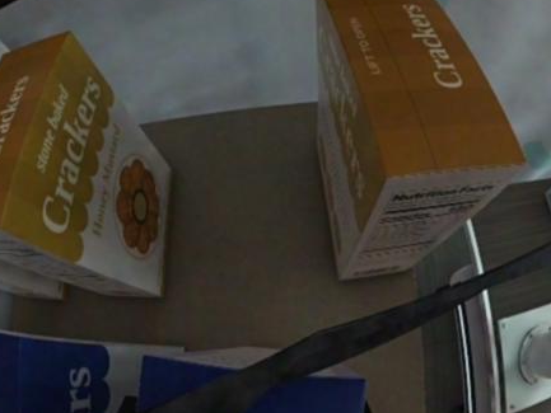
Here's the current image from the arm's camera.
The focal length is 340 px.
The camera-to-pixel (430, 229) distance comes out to 183 millimeters.
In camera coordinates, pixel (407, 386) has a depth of 265 millimeters.
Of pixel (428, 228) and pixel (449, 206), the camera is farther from pixel (428, 228).
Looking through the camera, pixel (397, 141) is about 121 millimeters away.
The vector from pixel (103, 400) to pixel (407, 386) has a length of 248 millimeters.
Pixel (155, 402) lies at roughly 86 millimeters from the camera.
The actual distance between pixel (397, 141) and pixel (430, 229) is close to 84 millimeters.
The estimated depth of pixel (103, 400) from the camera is 150 millimeters.
